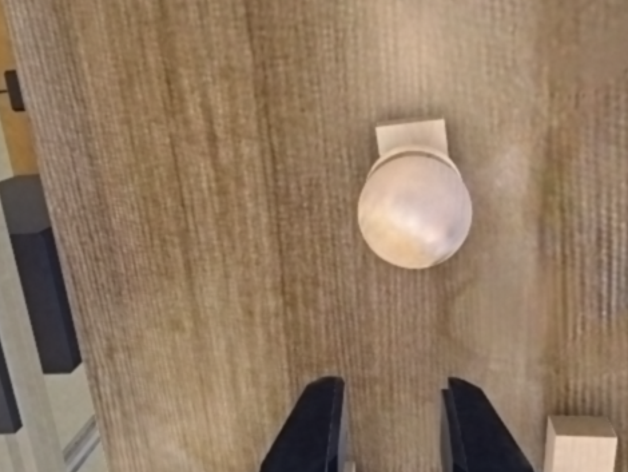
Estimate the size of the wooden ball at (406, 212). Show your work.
Real size ~ 4.1 cm
Opposite edges: (358, 212), (471, 212)
Size in the image = 471 - 358 = 113 px
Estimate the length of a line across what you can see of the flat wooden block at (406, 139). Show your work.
Real size ~ 2.9 cm
Opposite edges: (378, 143), (446, 135)
Size in the image = sqrt((446 - 378)**2 + (143 - 135)**2) = 68 px
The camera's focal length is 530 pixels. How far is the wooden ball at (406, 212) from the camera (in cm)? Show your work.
Distance = focal length * real size / size in the image = 530 * 4.1 / 113 = 19.2 cm
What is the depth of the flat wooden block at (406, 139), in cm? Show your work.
Distance = focal length * real size / size in the image = 530 * 2.9 / 68 = 22.6 cm
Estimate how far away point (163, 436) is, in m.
0.282
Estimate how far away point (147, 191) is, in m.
0.251
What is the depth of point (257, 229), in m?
0.252
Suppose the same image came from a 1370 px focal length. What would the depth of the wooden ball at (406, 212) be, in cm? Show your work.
Distance = focal length * real size / size in the image = 1370 * 4.1 / 113 = 49.7 cm
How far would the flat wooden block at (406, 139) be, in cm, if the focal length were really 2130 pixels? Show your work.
Distance = focal length * real size / size in the image = 2130 * 2.9 / 68 = 90.8 cm
